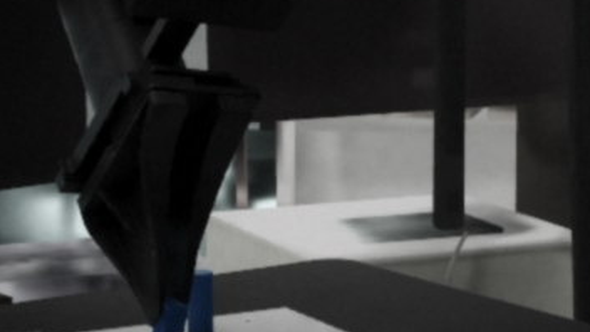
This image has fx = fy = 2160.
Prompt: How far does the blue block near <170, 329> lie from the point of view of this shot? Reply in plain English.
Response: In camera coordinates, the blue block near <170, 329> has a depth of 114 cm.

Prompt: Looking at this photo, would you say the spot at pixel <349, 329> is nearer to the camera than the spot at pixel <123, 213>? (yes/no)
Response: no

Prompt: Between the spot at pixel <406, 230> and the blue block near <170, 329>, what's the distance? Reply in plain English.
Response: Straight-line distance, the spot at pixel <406, 230> to the blue block near <170, 329>: 164 cm.

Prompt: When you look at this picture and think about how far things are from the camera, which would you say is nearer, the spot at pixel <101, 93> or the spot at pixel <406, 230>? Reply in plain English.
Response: Between the spot at pixel <101, 93> and the spot at pixel <406, 230>, the lens is nearest to the spot at pixel <101, 93>.

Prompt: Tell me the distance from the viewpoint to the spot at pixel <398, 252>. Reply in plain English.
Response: The spot at pixel <398, 252> is at a depth of 267 cm.

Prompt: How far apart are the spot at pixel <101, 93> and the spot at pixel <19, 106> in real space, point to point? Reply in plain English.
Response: The real-world distance between the spot at pixel <101, 93> and the spot at pixel <19, 106> is approximately 113 cm.

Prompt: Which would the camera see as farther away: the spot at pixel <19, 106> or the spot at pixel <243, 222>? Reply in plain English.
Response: From the camera's viewpoint, the farther of the spot at pixel <19, 106> and the spot at pixel <243, 222> is the spot at pixel <243, 222>.

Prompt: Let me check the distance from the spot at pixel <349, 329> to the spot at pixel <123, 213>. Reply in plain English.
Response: Between the spot at pixel <349, 329> and the spot at pixel <123, 213>, the distance is 30 cm.

